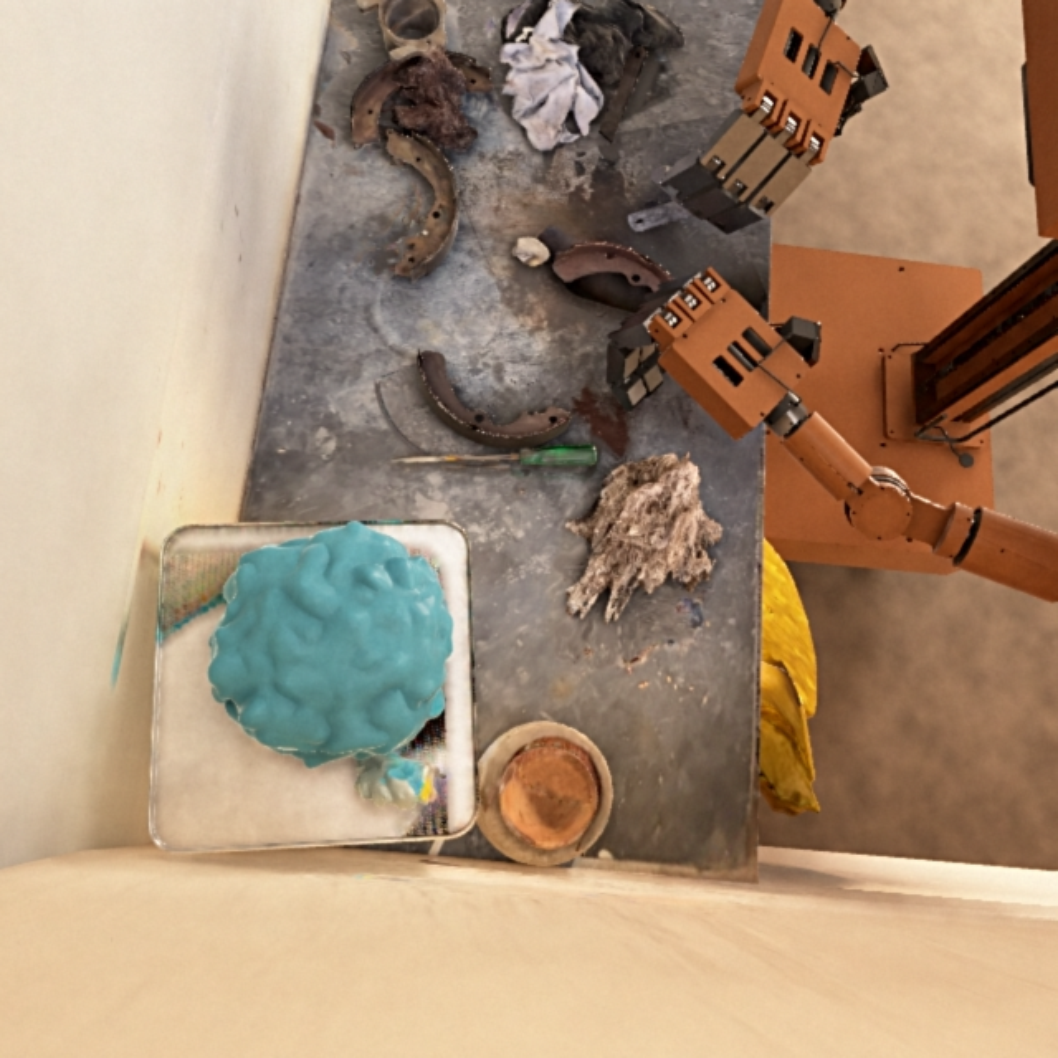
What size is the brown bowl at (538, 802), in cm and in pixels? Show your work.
True size ≈ 9.6 cm
Opposite edges: (548, 747), (548, 849)
Size in the image = 849 − 747 = 102 px
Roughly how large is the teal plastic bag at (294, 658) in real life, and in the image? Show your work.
True size ≈ 17.8 cm
Opposite edges: (208, 682), (451, 615)
Size in the image = √((451 − 208)² + (682 − 615)²) = 252 px
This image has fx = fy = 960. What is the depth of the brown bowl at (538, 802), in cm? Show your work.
Distance = focal length × true size ÷ size in the image = 960 × 9.6 ÷ 102 = 90.4 cm
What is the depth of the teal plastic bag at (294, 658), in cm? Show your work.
Distance = focal length × true size ÷ size in the image = 960 × 17.8 ÷ 252 = 67.8 cm
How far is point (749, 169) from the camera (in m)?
1.02
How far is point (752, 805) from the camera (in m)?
1.08
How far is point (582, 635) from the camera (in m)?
1.11
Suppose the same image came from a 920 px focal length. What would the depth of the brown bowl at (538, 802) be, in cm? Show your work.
Distance = focal length × true size ÷ size in the image = 920 × 9.6 ÷ 102 = 86.6 cm
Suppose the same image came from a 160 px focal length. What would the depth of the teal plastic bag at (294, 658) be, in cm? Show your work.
Distance = focal length × true size ÷ size in the image = 160 × 17.8 ÷ 252 = 11.3 cm
